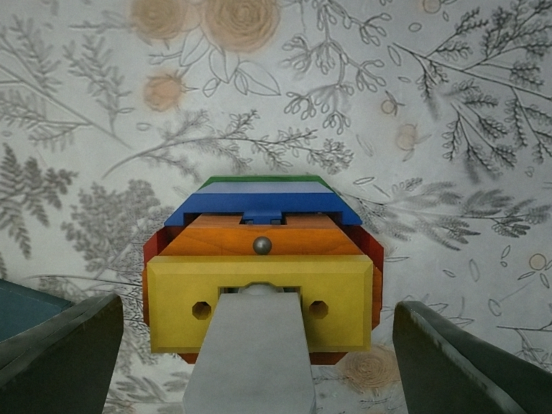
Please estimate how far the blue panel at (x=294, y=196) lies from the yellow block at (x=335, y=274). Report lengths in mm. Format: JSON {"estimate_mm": 42}
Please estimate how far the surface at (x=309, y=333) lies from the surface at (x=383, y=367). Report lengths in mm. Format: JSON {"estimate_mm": 140}
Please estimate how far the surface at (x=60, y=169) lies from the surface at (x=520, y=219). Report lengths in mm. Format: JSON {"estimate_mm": 248}
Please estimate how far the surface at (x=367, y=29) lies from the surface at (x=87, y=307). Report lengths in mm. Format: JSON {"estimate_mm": 187}
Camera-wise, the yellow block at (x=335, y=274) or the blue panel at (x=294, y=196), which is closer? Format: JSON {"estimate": "yellow block"}
